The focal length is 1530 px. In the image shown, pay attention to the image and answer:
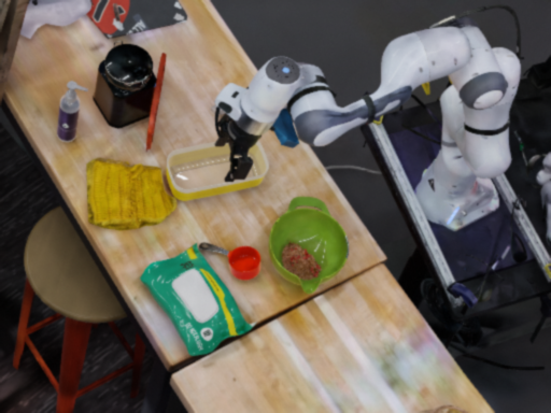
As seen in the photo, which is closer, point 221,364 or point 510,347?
point 221,364

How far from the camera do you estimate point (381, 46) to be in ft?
17.044

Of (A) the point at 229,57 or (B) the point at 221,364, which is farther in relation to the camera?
(A) the point at 229,57

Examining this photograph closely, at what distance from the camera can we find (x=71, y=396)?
4.084 metres

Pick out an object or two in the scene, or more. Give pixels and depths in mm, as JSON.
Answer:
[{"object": "stool", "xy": [70, 262], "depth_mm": 3765}, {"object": "red measuring cup", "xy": [240, 266], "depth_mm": 3536}, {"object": "yellow cloth", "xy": [116, 182], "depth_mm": 3589}, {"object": "pump bottle", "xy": [67, 118], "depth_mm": 3535}, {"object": "black canister", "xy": [132, 99], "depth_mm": 3593}, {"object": "green bowl", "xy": [311, 238], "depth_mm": 3599}]

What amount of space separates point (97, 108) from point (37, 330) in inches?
39.04

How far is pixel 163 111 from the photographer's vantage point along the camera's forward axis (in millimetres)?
3720

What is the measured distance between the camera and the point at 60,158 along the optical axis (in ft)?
11.820

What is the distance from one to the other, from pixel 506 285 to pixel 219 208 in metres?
0.788

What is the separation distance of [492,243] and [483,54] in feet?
2.406

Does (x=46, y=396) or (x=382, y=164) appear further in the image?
(x=46, y=396)

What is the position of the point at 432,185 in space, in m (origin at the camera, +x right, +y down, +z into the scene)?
(0.392, -0.052, 3.830)

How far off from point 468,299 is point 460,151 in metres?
0.372

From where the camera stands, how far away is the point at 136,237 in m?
3.535

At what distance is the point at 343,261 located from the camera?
3.519 meters

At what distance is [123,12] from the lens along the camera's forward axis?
12.593 feet

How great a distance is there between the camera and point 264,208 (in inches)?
143.14

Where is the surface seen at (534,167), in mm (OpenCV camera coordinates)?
(688, -104, 4071)
